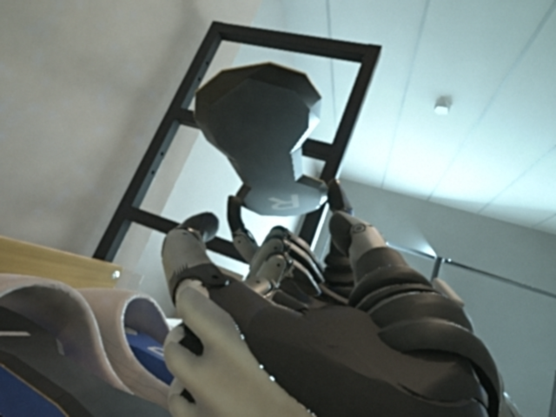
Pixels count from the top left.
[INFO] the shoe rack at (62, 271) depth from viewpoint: 404 millimetres.
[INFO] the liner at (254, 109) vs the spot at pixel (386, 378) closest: The spot at pixel (386, 378).
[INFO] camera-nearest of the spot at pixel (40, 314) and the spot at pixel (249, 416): The spot at pixel (249, 416).
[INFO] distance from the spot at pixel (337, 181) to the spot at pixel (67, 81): 359 millimetres.
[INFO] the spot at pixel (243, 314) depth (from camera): 90 millimetres.
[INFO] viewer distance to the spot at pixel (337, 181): 258 millimetres.
